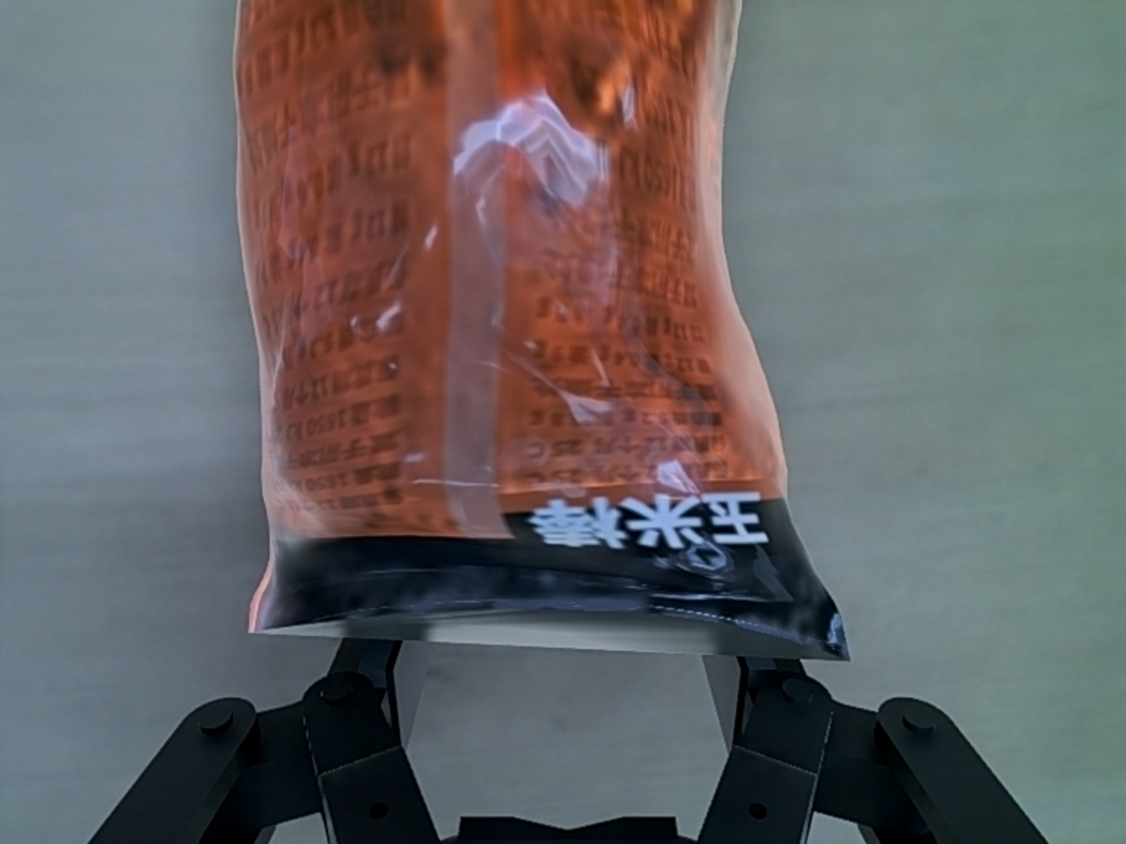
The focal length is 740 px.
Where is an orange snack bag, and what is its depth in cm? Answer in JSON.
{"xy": [443, 415], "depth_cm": 10.7}
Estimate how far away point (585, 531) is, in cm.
11.2
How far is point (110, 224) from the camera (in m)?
0.16
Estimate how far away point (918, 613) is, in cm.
20.6
